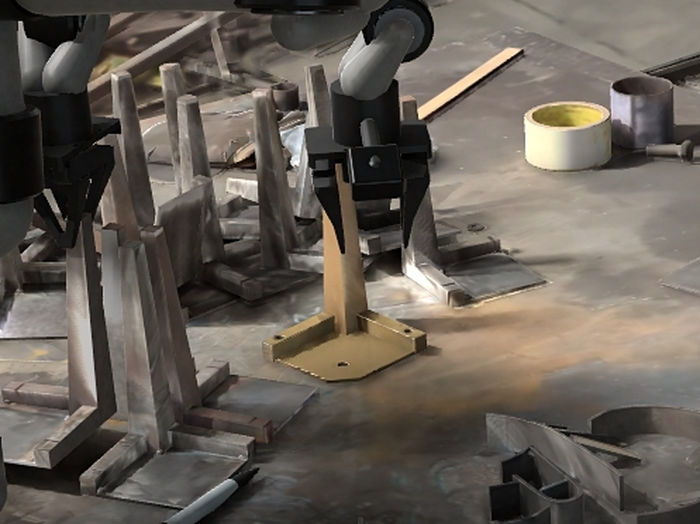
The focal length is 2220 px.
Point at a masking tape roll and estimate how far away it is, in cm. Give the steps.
Position in the image: (565, 141)
Edges: (525, 136), (610, 136)
Size in the image = 610 - 525 = 85 px
True size: about 10.1 cm
Depth = focal length * true size / size in the image = 2220 * 10.1 / 85 = 263.8 cm
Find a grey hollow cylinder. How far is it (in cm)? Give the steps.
Position in the image: (637, 120)
Edges: (611, 112), (674, 112)
Size in the image = 674 - 611 = 63 px
True size: about 7.7 cm
Depth = focal length * true size / size in the image = 2220 * 7.7 / 63 = 271.3 cm
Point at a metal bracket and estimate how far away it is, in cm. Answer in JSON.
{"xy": [151, 468], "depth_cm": 196.0}
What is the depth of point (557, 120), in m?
2.702
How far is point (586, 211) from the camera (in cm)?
250.7
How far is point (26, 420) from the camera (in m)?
2.002
